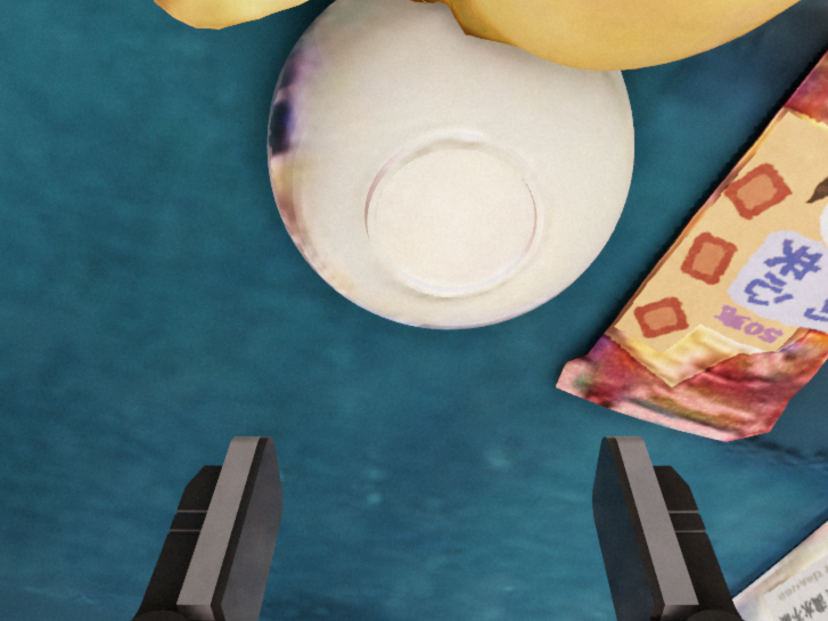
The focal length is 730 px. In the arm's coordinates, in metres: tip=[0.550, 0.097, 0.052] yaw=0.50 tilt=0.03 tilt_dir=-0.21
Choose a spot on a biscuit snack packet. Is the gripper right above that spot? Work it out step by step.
Biscuit snack packet: at (786, 205)
Where the gripper would land: (431, 239)
Error right in the image ≈ 0.121 m
Error up in the image ≈ -0.007 m, after correcting for the viewing angle (in raw pixels, the point is above the landing spot)
Image right, in the arm's axes = (cos(yaw), sin(yaw)) = (cos(0.50), sin(0.50)) = (0.878, 0.479)
Image up, in the arm's axes = (-sin(yaw), cos(yaw)) = (-0.479, 0.878)
Move = error right * image right + error up * image up = 0.121 * (0.878, 0.479) + (-0.007) * (-0.479, 0.878) = (0.110, 0.052) m
New position = tip + move = (0.550, 0.097) + (0.110, 0.052) = (0.660, 0.149) m
Length of the move = sqrt(0.110^2 + 0.052^2) = 0.122 m
Lined up (within 0.02 m)? 0.122 >= 0.02, so no
